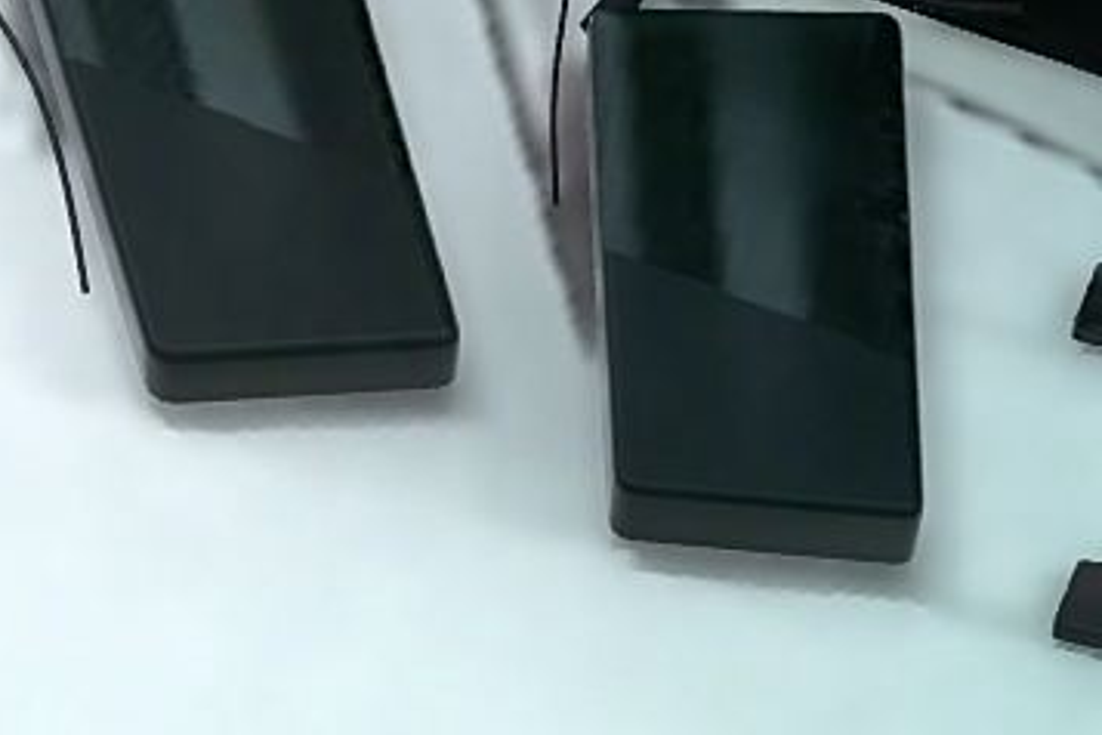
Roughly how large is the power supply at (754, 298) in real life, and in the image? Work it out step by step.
Real size ≈ 21.1 cm
Endpoints: (741, 9), (766, 552)
Apparent size = √((766 − 741)² + (552 − 9)²) = 544 px
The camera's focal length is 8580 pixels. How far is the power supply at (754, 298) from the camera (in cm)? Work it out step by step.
Depth = focal length × real size ÷ apparent size = 8580 × 21.1 ÷ 544 = 332.8 cm
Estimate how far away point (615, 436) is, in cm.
318.0
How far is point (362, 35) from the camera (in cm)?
326.2
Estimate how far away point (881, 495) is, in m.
3.164
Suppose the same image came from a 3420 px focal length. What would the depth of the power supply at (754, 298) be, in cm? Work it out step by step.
Depth = focal length × real size ÷ apparent size = 3420 × 21.1 ÷ 544 = 132.7 cm
